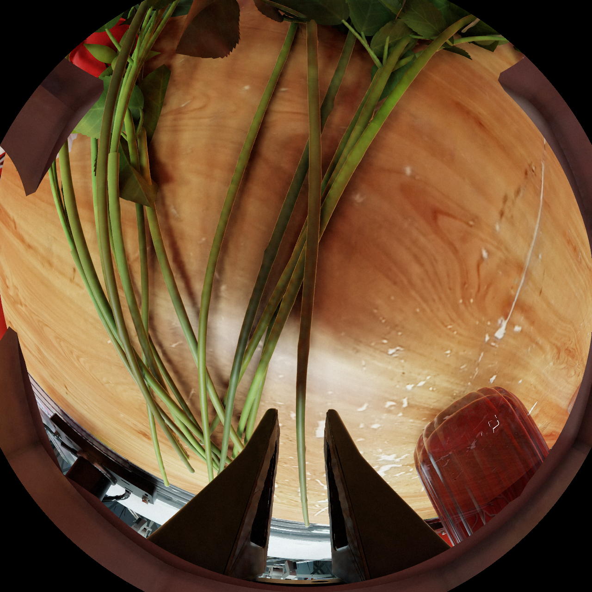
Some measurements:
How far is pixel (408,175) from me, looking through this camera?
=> Approximately 3.4 in.
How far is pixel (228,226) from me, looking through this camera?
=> Approximately 3.9 in.
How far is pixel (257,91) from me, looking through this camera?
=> Approximately 3.0 in.
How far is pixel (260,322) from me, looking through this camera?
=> Approximately 4.0 in.
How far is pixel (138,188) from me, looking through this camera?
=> Approximately 3.0 in.
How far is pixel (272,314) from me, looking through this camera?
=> Approximately 3.9 in.
